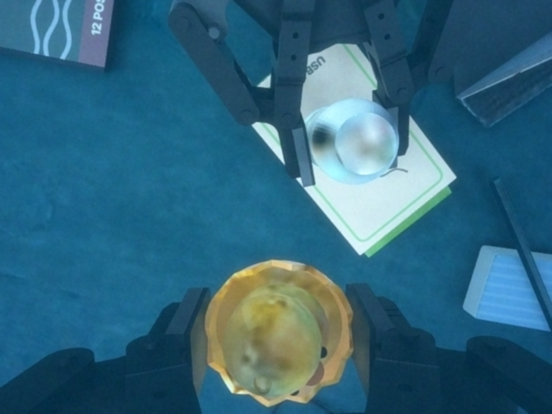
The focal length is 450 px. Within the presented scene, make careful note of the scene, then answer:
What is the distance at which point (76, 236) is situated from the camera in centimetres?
34.2

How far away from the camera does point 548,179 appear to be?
0.339 metres

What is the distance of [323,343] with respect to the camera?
0.463ft

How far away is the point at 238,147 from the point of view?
13.05 inches

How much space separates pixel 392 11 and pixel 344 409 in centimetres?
31.0

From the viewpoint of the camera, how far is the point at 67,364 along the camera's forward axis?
101 millimetres

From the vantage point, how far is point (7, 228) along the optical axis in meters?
0.340

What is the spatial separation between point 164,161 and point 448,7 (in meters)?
0.216

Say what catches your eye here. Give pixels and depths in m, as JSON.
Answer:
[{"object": "long dark rod", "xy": [545, 303], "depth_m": 0.326}]

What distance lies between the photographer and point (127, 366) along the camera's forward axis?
10.0 centimetres

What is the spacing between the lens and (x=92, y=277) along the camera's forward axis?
0.348 meters

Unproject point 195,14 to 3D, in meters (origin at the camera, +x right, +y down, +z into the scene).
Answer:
(-0.032, -0.077, 0.180)

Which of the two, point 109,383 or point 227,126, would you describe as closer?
point 109,383

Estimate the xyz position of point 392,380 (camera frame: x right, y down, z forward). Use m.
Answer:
(0.021, 0.032, 0.083)

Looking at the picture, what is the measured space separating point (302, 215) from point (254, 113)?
0.477 feet

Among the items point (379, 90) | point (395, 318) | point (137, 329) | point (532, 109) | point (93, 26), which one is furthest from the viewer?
point (137, 329)

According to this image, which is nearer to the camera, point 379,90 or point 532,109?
point 379,90

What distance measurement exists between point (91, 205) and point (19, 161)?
60 millimetres
